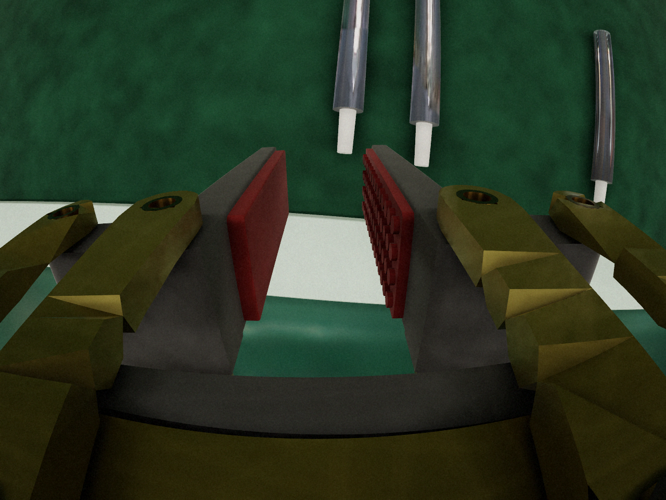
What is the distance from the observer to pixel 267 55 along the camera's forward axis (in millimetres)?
166

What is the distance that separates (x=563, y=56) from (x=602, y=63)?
0.030m

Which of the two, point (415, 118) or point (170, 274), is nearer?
point (170, 274)

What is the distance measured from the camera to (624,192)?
18.1cm

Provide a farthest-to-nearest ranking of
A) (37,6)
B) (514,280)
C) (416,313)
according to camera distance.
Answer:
(37,6), (416,313), (514,280)

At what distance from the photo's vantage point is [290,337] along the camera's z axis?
0.645 feet

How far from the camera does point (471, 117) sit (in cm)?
17.4

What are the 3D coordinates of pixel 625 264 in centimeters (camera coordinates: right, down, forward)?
(3.4, 0.2, 2.9)

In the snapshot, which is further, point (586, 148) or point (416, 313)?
point (586, 148)

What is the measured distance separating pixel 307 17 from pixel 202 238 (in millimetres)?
176

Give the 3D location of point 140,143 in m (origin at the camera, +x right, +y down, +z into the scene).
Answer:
(-0.116, -0.064, 0.176)

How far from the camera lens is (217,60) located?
6.55 inches

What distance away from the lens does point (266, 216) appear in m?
0.071

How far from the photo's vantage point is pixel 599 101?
163 millimetres

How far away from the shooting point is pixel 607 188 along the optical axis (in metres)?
0.181

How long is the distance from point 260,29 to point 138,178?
0.375 feet

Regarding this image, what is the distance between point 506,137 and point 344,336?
15.3 cm
